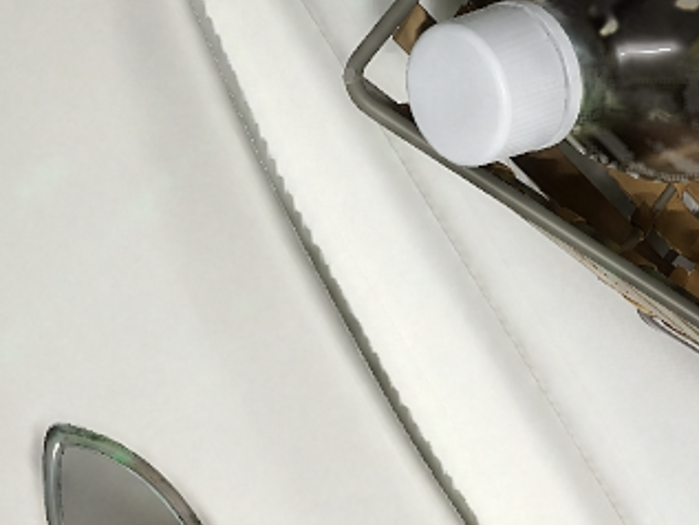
I want to know how far the spot at pixel x=351, y=369 is from the spot at pixel x=162, y=146. Measure in centimeters. A rough figure will do. Format: JSON -> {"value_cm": 7}
distance from camera to the spot at pixel x=334, y=376, in centimeters? A rough figure will do. Format: JSON -> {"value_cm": 113}
Tell me the distance from the viewpoint to the spot at pixel x=162, y=146. Measure in centimeters. A rough figure will do. Format: JSON -> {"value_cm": 116}
